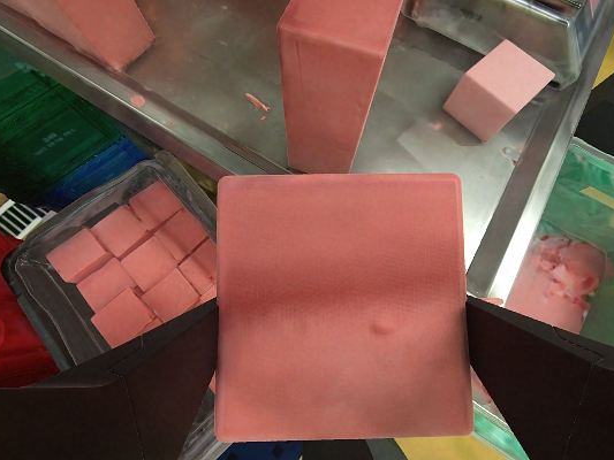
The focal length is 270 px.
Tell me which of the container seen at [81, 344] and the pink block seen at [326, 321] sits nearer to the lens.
the pink block

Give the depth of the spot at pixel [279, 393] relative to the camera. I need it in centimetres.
8.8 centimetres

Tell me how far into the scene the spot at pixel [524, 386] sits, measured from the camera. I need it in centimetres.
6.7 centimetres

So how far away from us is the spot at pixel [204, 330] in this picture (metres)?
0.083 metres

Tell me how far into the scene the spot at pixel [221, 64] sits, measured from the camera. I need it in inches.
17.7 inches

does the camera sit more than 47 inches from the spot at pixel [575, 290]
no

